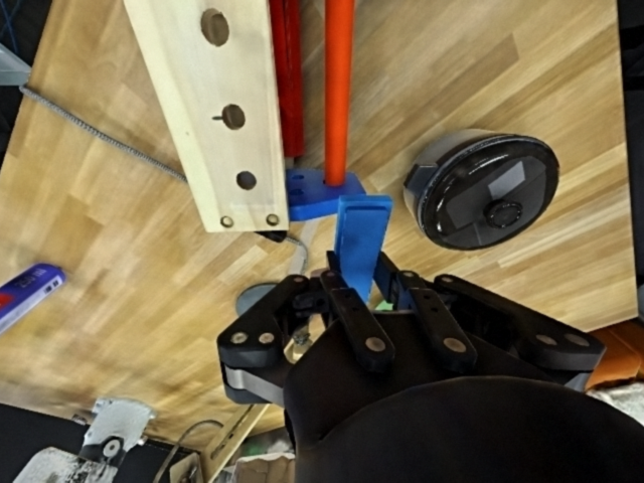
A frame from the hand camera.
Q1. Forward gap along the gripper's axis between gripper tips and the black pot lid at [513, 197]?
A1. 2.3 in

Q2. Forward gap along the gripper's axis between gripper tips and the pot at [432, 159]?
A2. 3.7 in

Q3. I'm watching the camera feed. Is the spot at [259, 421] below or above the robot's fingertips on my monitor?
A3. below

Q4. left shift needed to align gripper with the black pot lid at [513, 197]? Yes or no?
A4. no

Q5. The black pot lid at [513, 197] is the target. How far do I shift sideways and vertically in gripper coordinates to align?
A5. right by 6.2 in, up by 1.7 in

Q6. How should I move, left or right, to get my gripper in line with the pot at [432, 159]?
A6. right

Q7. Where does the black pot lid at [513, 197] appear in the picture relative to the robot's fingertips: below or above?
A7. above

